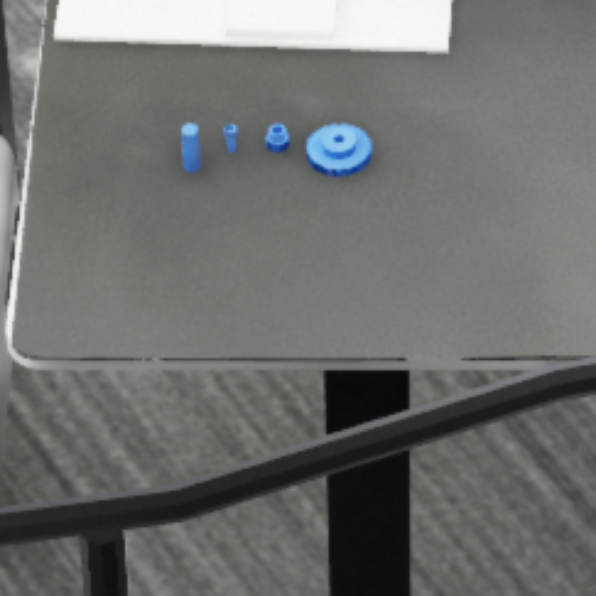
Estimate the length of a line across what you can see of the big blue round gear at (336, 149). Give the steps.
Real size ~ 6.2 cm
Edges: (307, 149), (372, 149)
Apparent size = 372 - 307 = 65 px
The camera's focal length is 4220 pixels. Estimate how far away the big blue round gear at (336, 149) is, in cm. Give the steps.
Distance from the camera = focal length * real size / apparent size = 4220 * 6.2 / 65 = 402.5 cm
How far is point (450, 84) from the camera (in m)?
4.111
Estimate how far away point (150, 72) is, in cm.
410.3
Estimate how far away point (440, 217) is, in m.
3.976
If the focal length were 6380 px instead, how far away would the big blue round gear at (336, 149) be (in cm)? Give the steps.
Distance from the camera = focal length * real size / apparent size = 6380 * 6.2 / 65 = 608.6 cm
